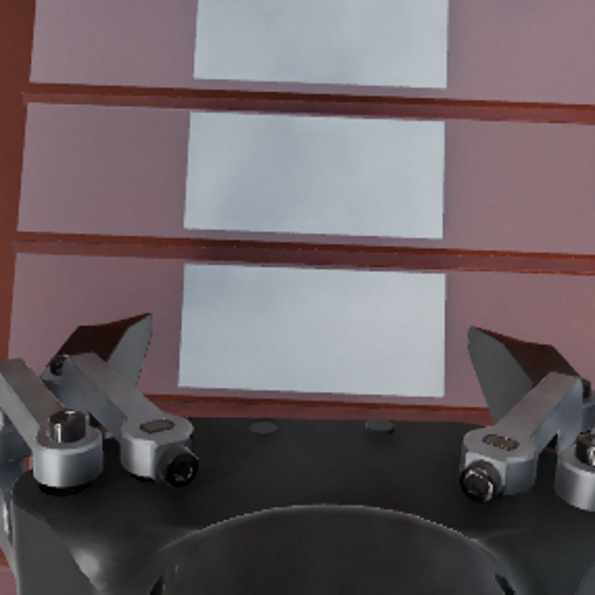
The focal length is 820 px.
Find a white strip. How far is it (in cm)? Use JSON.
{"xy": [303, 32], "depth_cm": 24.7}
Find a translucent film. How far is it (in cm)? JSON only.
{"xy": [136, 184], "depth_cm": 24.3}
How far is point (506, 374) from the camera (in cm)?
18.8
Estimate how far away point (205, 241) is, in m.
0.243
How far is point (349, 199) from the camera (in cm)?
24.1
